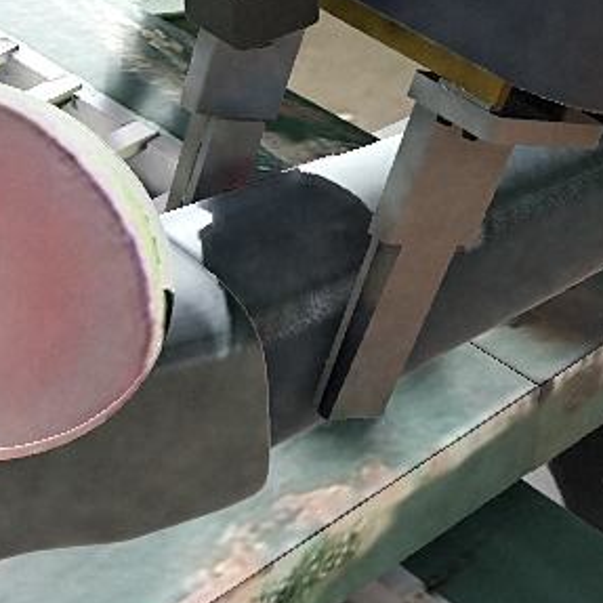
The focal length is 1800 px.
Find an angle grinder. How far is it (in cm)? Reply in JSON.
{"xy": [70, 358], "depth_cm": 36.2}
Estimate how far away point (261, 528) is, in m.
0.497
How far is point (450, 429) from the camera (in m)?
0.524
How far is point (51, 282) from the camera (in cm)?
37.2
